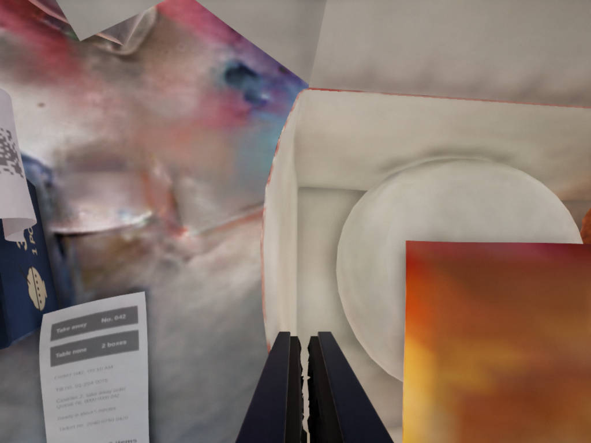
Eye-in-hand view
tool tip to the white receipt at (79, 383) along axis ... 11.8 cm
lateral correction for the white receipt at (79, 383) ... left
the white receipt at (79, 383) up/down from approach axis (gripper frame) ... 4.8 cm down
